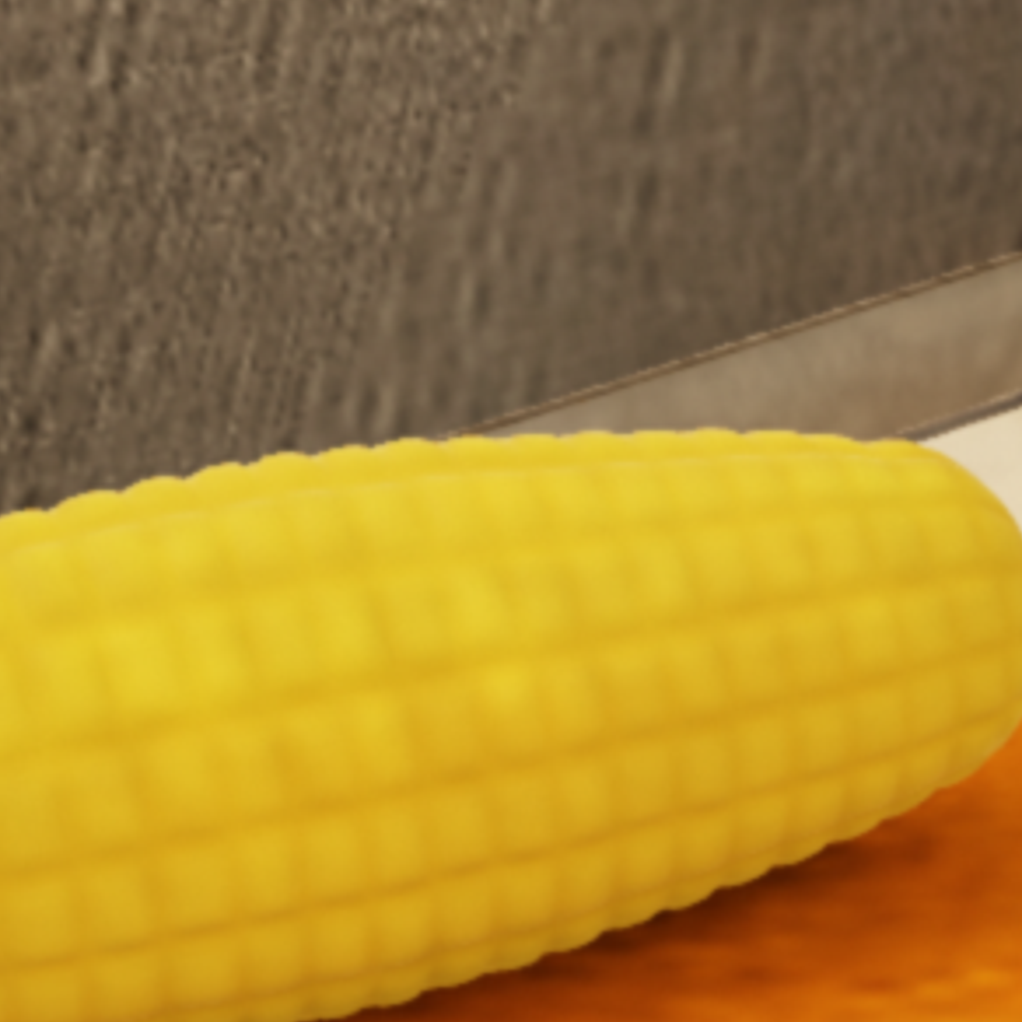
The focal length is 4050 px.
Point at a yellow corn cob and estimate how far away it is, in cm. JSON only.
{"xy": [351, 747], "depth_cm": 24.5}
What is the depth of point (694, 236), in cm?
57.1
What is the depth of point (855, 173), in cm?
59.0
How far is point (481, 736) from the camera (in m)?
0.249
